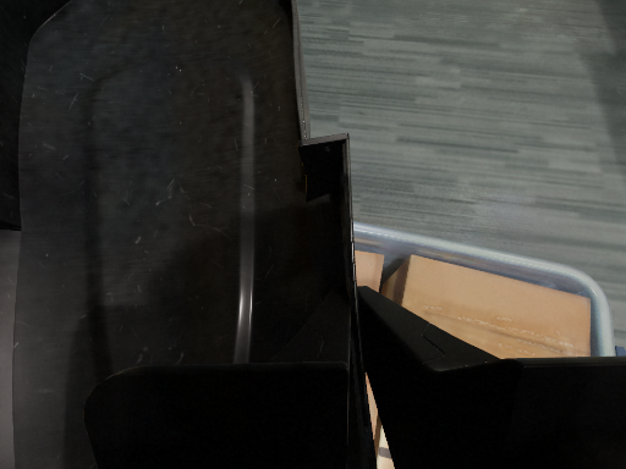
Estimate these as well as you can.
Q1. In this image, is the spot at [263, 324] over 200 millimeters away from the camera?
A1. No.

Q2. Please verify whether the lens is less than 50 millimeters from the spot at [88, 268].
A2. No.

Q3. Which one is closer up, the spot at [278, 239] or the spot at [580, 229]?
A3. spot at [278, 239]

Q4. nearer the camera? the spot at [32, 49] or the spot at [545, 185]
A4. spot at [32, 49]

